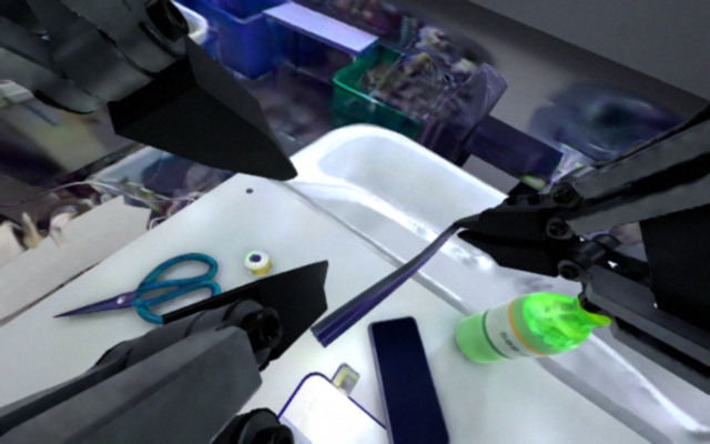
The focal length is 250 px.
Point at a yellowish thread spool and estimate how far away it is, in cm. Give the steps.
Position in the image: (255, 258)
Edge pixels: (252, 249), (264, 275)
Size in pixels = √((264 − 252)² + (275 − 249)²) = 29 px
Physical size ≈ 4.6 cm
Depth = focal length × physical size / size in pixels = 250 × 4.6 / 29 = 39.7 cm
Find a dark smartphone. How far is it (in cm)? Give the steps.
Position in the image: (418, 396)
Edge pixels: (378, 388), (432, 378)
Size in pixels = √((432 − 378)² + (388 − 378)²) = 55 px
Physical size ≈ 8.1 cm
Depth = focal length × physical size / size in pixels = 250 × 8.1 / 55 = 36.8 cm
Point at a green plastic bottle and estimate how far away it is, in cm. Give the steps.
Position in the image: (554, 328)
Edge pixels: (524, 294), (533, 357)
Size in pixels = √((533 − 524)² + (357 − 294)²) = 64 px
Physical size ≈ 7.1 cm
Depth = focal length × physical size / size in pixels = 250 × 7.1 / 64 = 27.7 cm
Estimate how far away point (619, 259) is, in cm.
9.2
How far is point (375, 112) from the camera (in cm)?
140.8
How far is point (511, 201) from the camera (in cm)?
11.2
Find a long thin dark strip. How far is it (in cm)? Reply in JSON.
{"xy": [336, 320], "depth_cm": 11.4}
